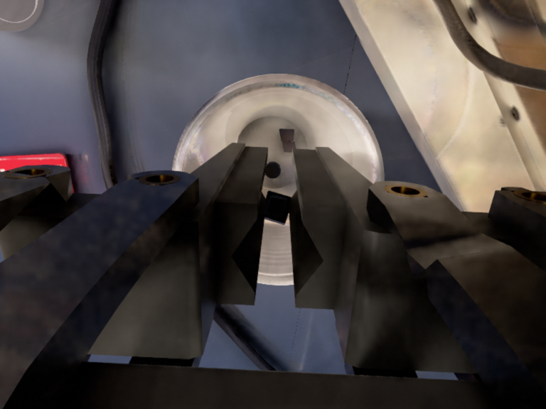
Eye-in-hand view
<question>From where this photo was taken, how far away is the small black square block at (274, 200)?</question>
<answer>I'd say 11.6 centimetres.</answer>
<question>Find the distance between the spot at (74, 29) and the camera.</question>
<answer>I'd estimate 18.2 centimetres.</answer>
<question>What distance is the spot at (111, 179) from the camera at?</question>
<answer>Around 19.8 centimetres.</answer>
